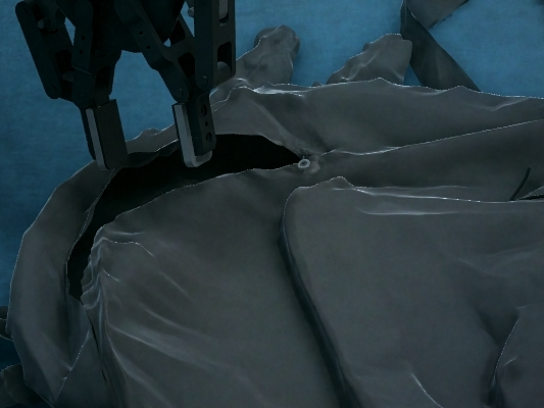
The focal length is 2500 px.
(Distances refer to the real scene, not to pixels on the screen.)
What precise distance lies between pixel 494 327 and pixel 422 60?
0.23 meters

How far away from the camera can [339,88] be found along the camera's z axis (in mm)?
1558

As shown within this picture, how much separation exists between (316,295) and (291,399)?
0.07 metres

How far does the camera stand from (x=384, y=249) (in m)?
1.47

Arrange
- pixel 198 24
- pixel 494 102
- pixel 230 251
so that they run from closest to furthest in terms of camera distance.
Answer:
1. pixel 198 24
2. pixel 230 251
3. pixel 494 102

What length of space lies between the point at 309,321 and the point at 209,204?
9.6 centimetres

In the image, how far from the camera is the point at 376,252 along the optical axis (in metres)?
1.47

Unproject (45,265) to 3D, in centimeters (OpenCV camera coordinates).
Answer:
(-12.9, 3.5, 142.6)

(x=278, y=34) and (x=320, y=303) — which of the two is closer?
(x=320, y=303)

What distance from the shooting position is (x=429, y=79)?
5.263 feet

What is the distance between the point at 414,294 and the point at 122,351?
0.664ft

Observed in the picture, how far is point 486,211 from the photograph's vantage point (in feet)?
4.93

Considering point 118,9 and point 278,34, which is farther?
point 278,34

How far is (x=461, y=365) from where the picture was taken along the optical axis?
1.43 metres

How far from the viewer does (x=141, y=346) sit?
53.15 inches

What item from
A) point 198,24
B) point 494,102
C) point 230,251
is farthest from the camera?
point 494,102

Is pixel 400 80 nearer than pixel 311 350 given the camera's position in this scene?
No

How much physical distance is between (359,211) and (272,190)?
2.37 inches

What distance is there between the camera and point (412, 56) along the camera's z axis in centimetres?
162.1

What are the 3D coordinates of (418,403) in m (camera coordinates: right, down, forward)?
(0.081, 0.110, 1.374)

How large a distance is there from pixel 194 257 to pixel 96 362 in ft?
0.43

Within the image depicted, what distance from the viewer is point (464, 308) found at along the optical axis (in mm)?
1461

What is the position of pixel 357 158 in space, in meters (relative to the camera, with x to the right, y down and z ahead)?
(0.052, -0.028, 1.529)
